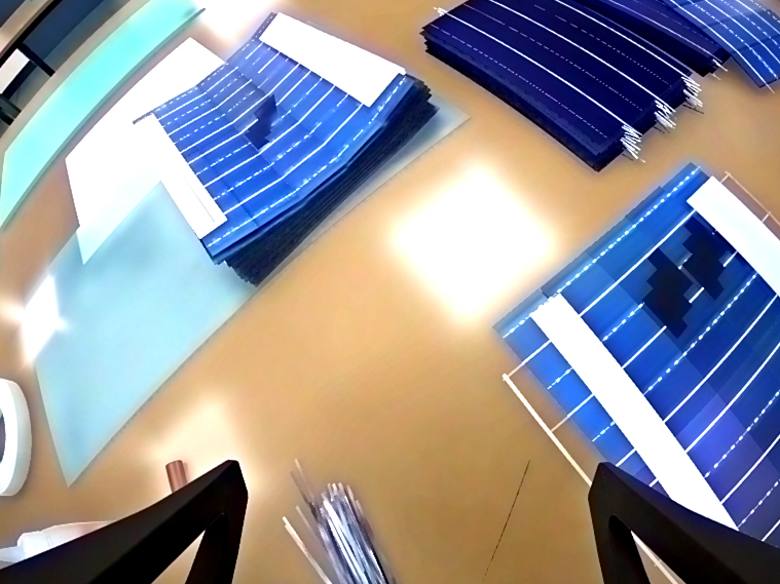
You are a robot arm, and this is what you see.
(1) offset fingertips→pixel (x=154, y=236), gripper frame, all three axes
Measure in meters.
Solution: Left 0.219 metres, up 0.015 metres, forward 0.240 metres.
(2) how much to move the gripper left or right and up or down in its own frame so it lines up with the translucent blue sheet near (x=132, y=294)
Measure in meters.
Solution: Left 0.232 metres, down 0.024 metres.
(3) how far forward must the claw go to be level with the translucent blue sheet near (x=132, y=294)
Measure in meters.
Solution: 0.209 metres.
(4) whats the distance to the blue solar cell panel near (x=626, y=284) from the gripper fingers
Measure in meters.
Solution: 0.173 metres.
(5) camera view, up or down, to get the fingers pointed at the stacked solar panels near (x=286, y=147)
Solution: Up.
